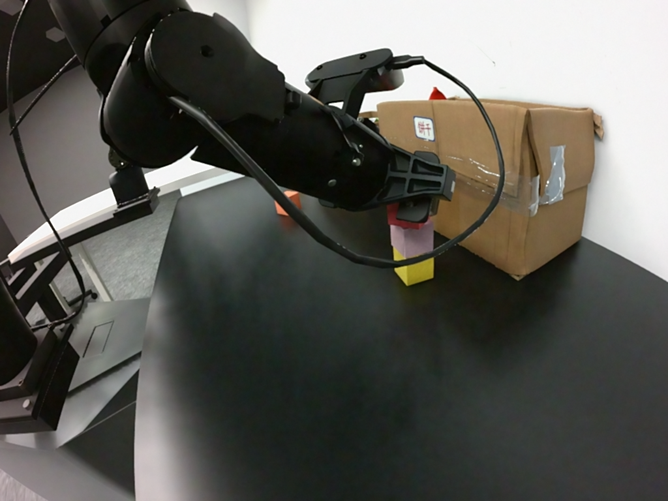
the light pink cube located at 411,237 further than 60 centimetres from cam
no

Calculate the distance from the light pink cube located at 411,237 to point 359,434.
19.3 centimetres

Where along the depth axis is point 557,129, counting from the camera?
22.9 centimetres

If you measured from the camera, would point 359,434 or point 546,0 be closer?
point 359,434

